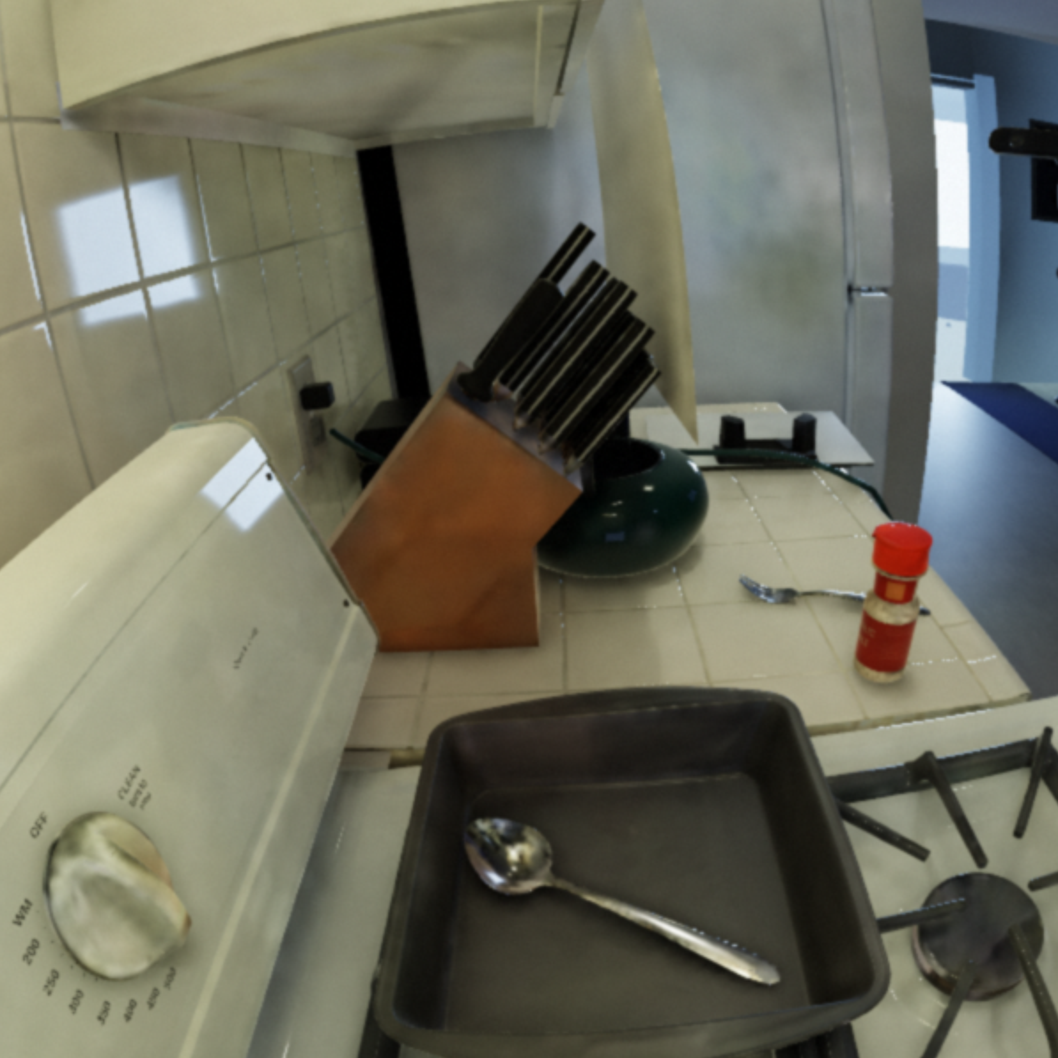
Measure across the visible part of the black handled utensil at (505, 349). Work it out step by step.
Physical size: about 10.4 cm
Endpoints: (466, 396), (559, 287)
Apparent size = sqrt((559 - 466)^2 + (396 - 287)^2) = 143 px
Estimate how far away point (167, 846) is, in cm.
22.9
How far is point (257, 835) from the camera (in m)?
0.277
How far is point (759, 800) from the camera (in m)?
0.390
